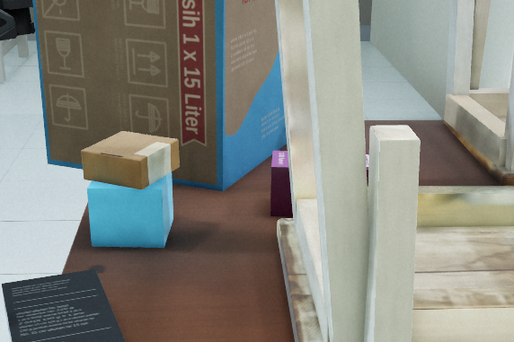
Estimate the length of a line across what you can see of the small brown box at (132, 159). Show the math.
Physical span ~ 11.7 cm
Endpoints: (80, 152), (178, 167)
Span in pixels = sqrt((178 - 80)**2 + (167 - 152)**2) = 99 px
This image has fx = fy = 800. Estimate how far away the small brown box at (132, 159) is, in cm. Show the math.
Distance = focal length * physical span / span in pixels = 800 * 11.7 / 99 = 94.5 cm
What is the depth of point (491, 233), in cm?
95.0
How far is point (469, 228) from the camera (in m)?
0.96
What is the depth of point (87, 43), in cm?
109.9
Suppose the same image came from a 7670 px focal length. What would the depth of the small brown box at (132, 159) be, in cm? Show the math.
Distance = focal length * physical span / span in pixels = 7670 * 11.7 / 99 = 906.5 cm
